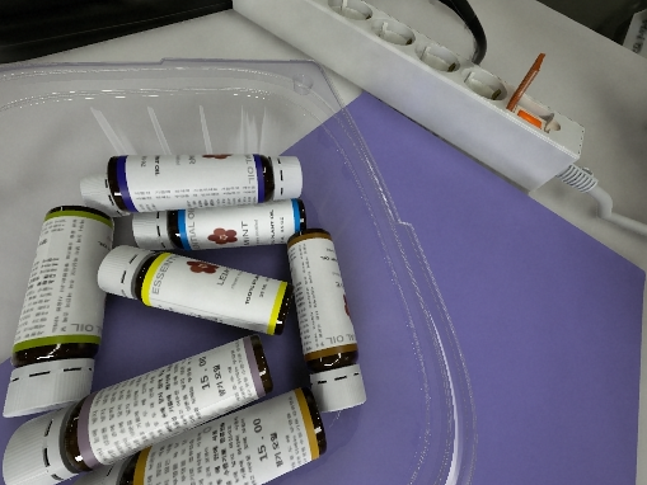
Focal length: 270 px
how far is it the white power strip seen at 347,38 to the white bottle seen at 89,448
[cm] Answer: ~28.1 centimeters
Is pixel 224,376 nearer the camera than the white power strip seen at 347,38 is? Answer yes or no. Answer: Yes
Ranking pixel 256,347 and pixel 512,338 by distance from the camera, which comes out farther? Answer: Pixel 512,338
Give an estimate of the distance between pixel 64,326 and pixel 512,338. [cm] Answer: ~21.2 centimeters
Of pixel 80,285 and the white bottle seen at 89,448, which sits deeper in the scene? Answer: Pixel 80,285
When you look at this photo, can you tell me which of the two, pixel 108,215 or pixel 64,326, is positioned farther away from the camera that took it? Answer: Pixel 108,215
Say the depth of pixel 83,395. [cm] Answer: ~9.5 centimeters
